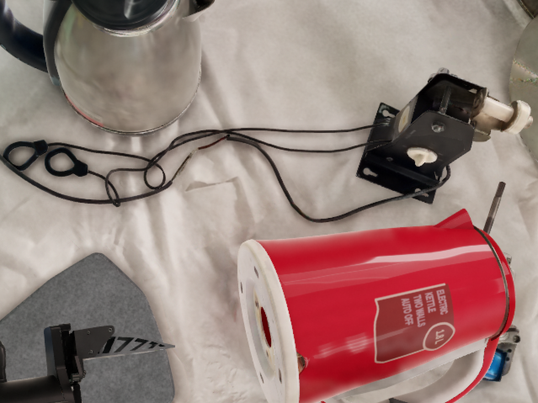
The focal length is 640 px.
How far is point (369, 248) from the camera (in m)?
0.594
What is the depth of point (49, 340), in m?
0.509
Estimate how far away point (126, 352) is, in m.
0.531
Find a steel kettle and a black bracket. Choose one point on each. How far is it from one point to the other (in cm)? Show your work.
Steel kettle: at (136, 70), depth ≈ 62.8 cm
Black bracket: at (472, 115), depth ≈ 67.4 cm
Gap in the image plane ≈ 34.6 cm
Depth gap = 67.4 - 62.8 = 4.6 cm
Straight-line distance = √(gap in the image plane² + depth gap²) = √(34.6² + 4.6²) = 34.9 cm
